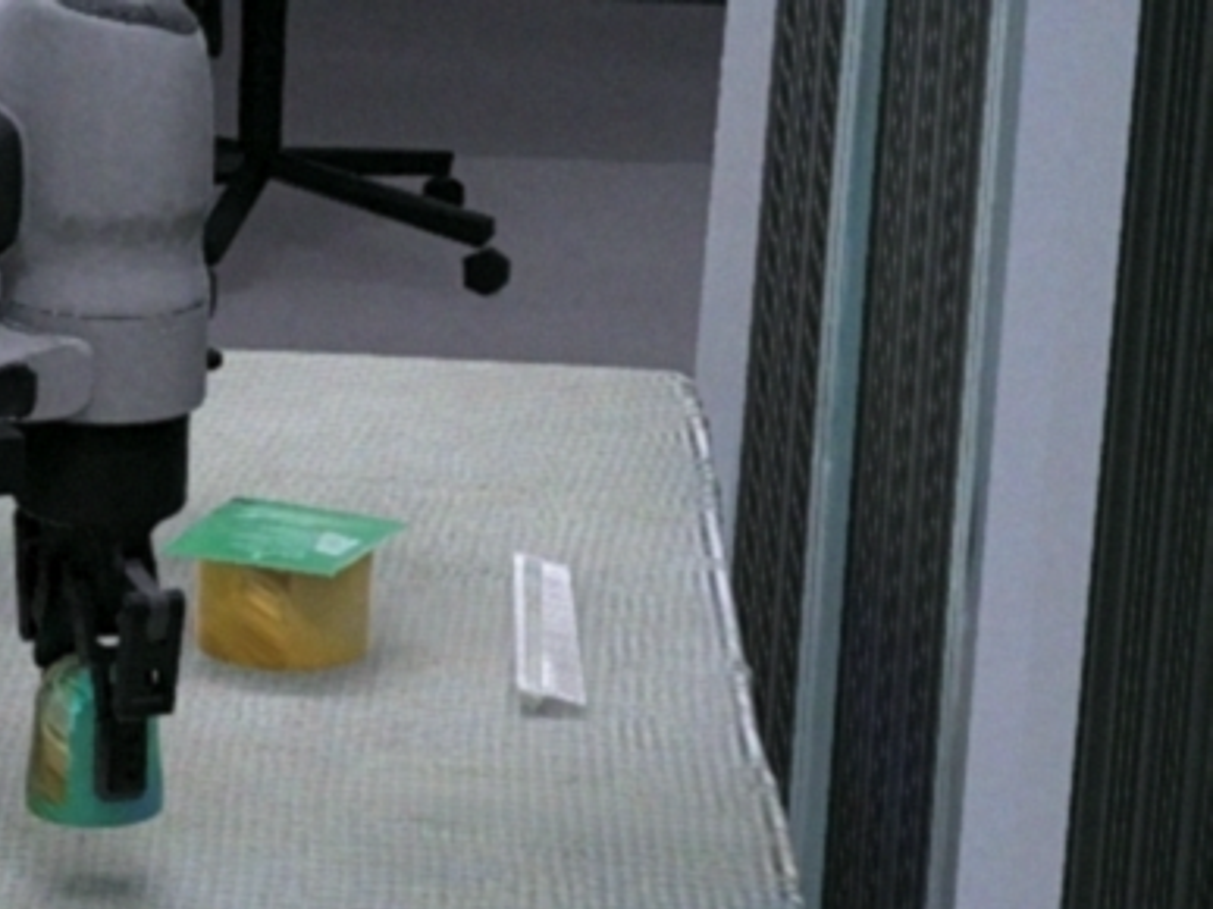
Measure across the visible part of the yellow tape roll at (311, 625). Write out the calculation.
Real size ≈ 8.8 cm
Edge pixels: (195, 609), (372, 609)
Size in the image = 372 − 195 = 177 px
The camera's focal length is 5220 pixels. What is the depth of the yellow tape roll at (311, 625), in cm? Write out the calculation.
Distance from the camera = focal length × real size ÷ size in the image = 5220 × 8.8 ÷ 177 = 259.5 cm
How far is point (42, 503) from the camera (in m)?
2.192
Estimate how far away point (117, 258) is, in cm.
214.9
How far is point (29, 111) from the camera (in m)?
2.136
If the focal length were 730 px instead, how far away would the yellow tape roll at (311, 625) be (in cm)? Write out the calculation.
Distance from the camera = focal length × real size ÷ size in the image = 730 × 8.8 ÷ 177 = 36.3 cm
